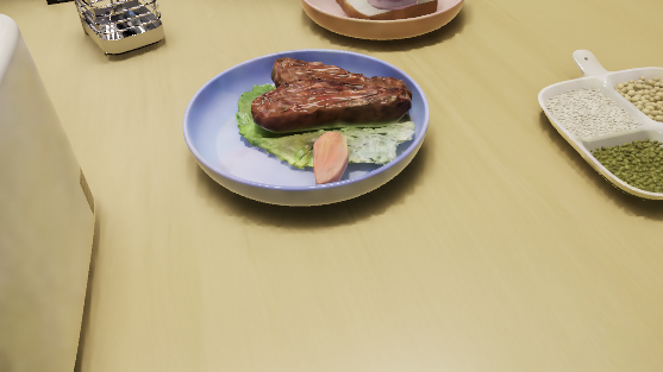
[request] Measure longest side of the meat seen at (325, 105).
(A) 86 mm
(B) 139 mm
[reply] B
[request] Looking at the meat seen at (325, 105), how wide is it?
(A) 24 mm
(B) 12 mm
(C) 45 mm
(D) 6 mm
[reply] C
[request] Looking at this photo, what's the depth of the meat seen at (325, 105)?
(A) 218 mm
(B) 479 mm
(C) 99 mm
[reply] B
